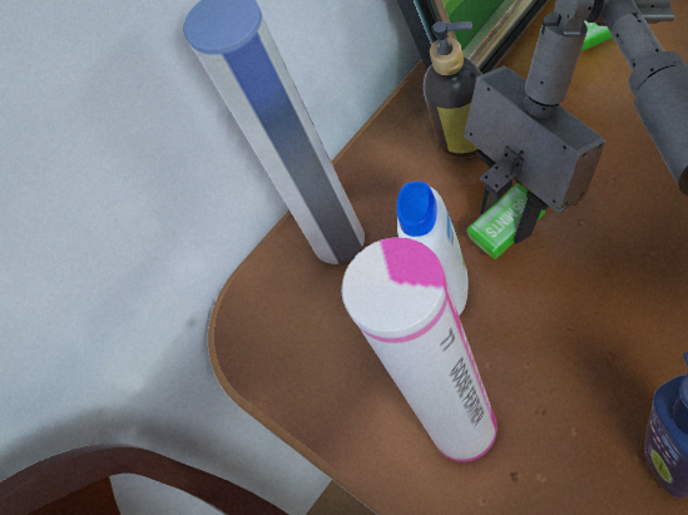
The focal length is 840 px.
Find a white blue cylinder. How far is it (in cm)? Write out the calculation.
Pixel: (263, 103)
Endpoints: (262, 163), (318, 135)
Size in the image = sqrt((318 - 262)^2 + (163 - 135)^2) = 63 px
Actual size: about 6.3 cm
Distance = focal length * actual size / size in the image = 840 * 6.3 / 63 = 84.0 cm
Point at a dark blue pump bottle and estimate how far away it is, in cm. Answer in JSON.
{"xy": [669, 461], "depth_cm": 77.2}
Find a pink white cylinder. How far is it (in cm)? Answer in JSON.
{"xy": [460, 407], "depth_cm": 74.6}
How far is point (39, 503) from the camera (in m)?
0.761
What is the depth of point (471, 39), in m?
1.132
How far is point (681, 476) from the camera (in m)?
0.773
